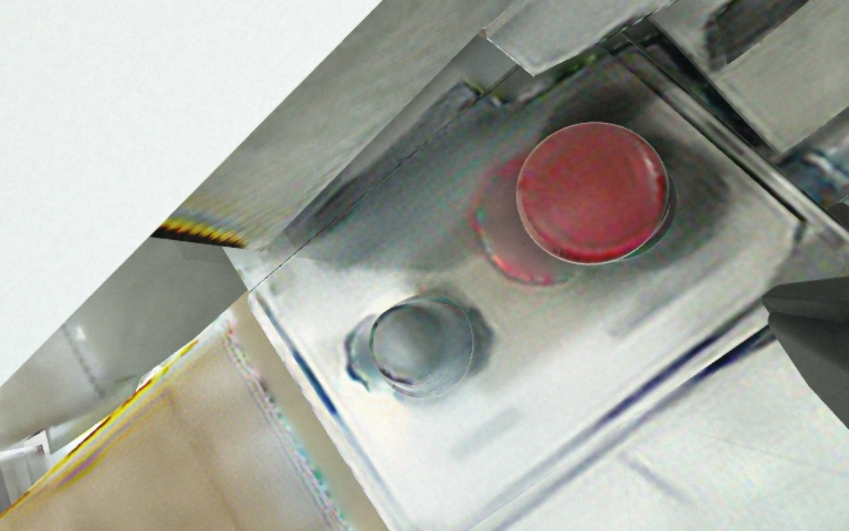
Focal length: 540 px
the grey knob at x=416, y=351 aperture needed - 3.1 cm.
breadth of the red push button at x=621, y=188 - 3.7 cm.
